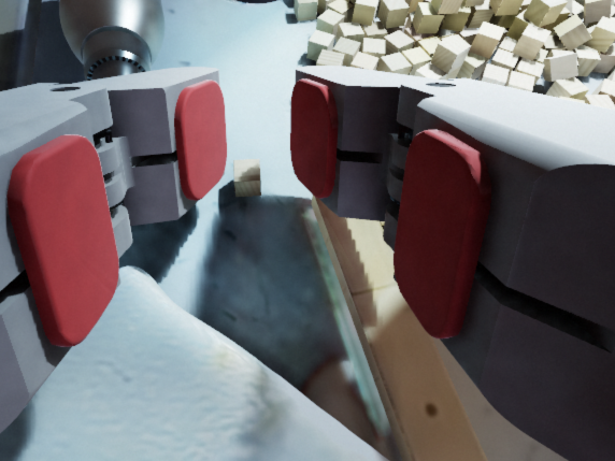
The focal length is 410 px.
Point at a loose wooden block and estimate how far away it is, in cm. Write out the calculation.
Position in the image: (247, 171)
Opposite edges: (247, 159), (247, 196)
Apparent span = 196 − 159 = 37 px
Actual span ≈ 1.4 cm
Distance = focal length × actual span / apparent span = 410 × 1.4 / 37 = 15.5 cm
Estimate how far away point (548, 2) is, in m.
0.176
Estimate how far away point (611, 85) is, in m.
0.177
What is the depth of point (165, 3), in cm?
22.5
